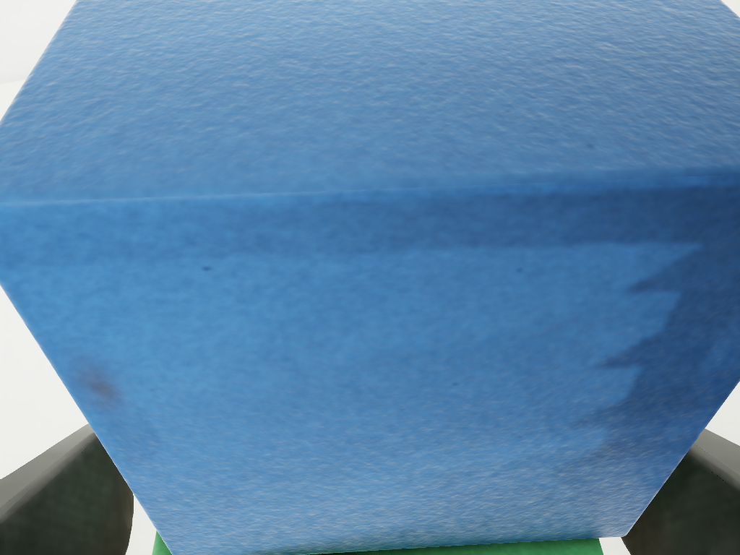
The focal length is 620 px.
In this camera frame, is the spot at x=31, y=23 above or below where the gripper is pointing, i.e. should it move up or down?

up

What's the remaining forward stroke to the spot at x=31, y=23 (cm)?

25.7 cm

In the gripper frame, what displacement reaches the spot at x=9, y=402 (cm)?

11.1 cm left, 3.3 cm down and 8.0 cm forward

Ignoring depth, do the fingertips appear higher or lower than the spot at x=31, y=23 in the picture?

lower

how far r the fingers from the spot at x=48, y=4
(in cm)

31.5 cm

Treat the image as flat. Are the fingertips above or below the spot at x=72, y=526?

above

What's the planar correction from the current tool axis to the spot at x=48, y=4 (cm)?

15.5 cm left and 9.7 cm up

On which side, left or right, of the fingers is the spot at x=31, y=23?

left

